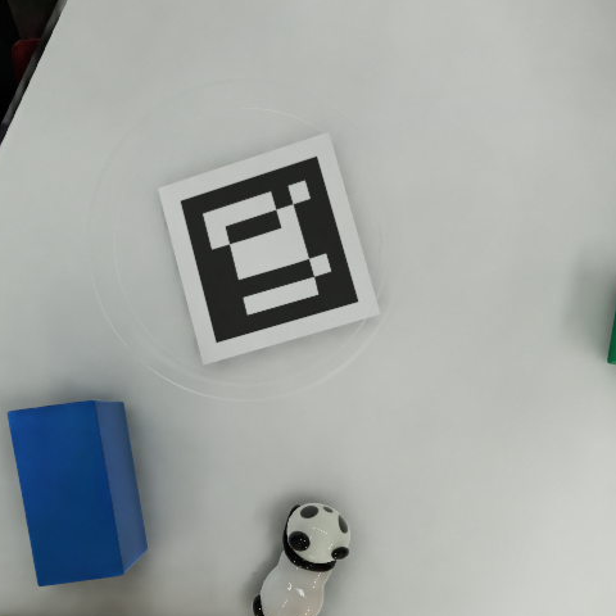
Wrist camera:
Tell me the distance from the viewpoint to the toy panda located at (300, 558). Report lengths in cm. 15.7 centimetres.
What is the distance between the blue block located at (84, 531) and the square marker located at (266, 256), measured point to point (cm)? 11.8 centimetres.
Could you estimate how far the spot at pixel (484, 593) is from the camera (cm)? 17.0 centimetres.
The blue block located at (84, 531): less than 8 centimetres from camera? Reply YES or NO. NO.
